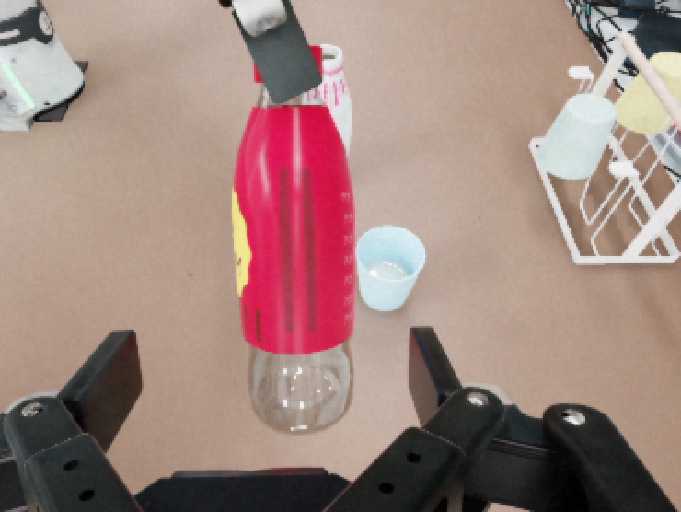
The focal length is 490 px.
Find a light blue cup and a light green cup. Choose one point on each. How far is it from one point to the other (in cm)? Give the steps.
Light blue cup: pixel (387, 258), depth ~ 60.4 cm
Light green cup: pixel (584, 151), depth ~ 59.6 cm
Difference in the image plane ~ 27.0 cm
Depth difference = 60.4 - 59.6 = 0.8 cm
Total distance = sqrt(difference in the image plane**2 + depth difference**2) = sqrt(27.0**2 + 0.8**2) = 27.0 cm
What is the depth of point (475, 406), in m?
0.108
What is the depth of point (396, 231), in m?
0.568
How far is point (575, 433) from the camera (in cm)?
9.9
